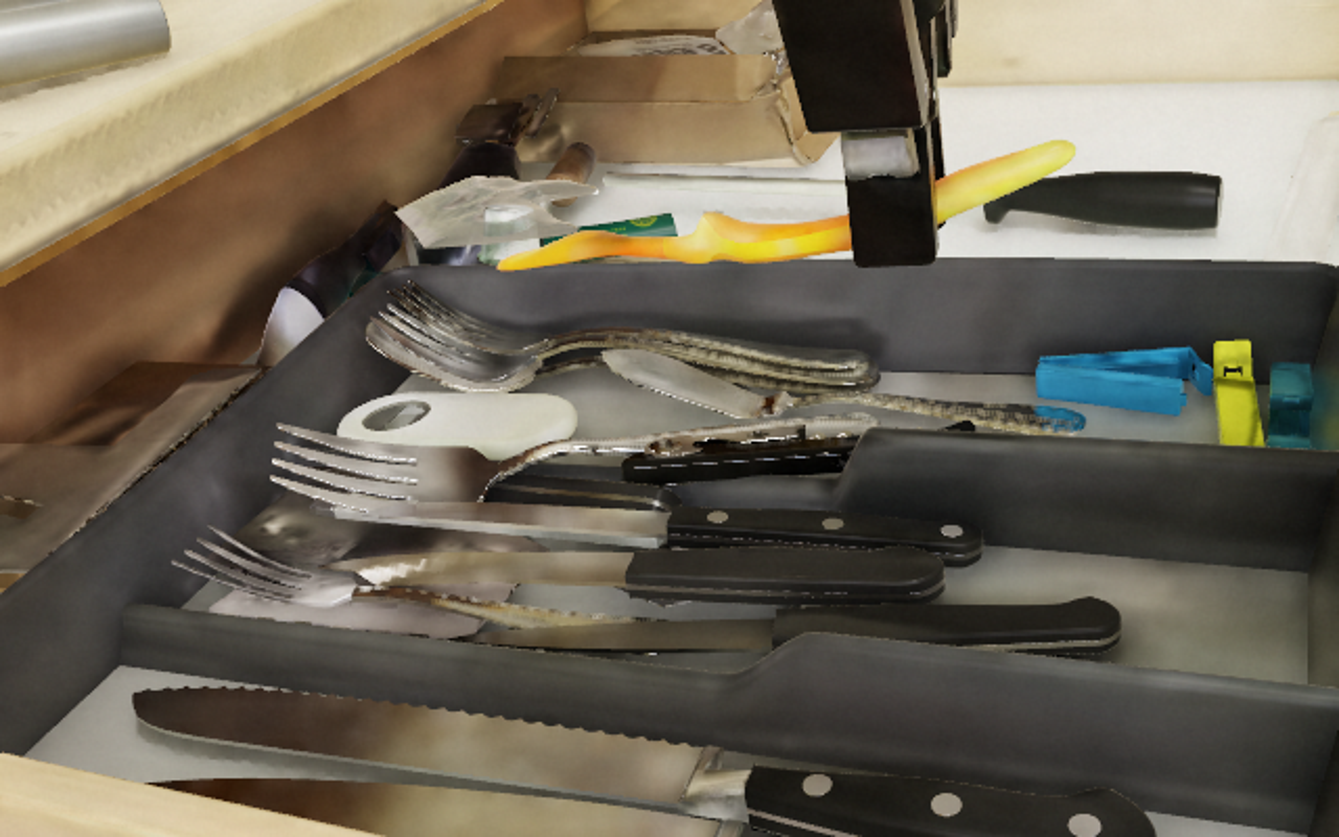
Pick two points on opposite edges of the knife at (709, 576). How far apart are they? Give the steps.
Actual size: about 20.0 cm
Edge pixels: (362, 576), (945, 576)
Size in pixels = 945 - 362 = 583 px
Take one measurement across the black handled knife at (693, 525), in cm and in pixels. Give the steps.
Actual size: about 20.5 cm
Edge pixels: (393, 506), (983, 545)
Size in pixels = sqrt((983 - 393)^2 + (545 - 506)^2) = 591 px
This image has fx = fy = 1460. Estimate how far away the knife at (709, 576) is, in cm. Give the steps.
Depth = focal length * actual size / size in pixels = 1460 * 20.0 / 583 = 50.1 cm
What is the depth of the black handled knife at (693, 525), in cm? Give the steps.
Depth = focal length * actual size / size in pixels = 1460 * 20.5 / 591 = 50.6 cm
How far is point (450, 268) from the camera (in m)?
0.656
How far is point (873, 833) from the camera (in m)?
0.367
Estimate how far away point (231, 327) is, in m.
0.711
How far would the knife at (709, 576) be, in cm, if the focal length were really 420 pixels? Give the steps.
Depth = focal length * actual size / size in pixels = 420 * 20.0 / 583 = 14.4 cm
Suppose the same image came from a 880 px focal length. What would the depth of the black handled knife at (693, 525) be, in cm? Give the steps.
Depth = focal length * actual size / size in pixels = 880 * 20.5 / 591 = 30.5 cm
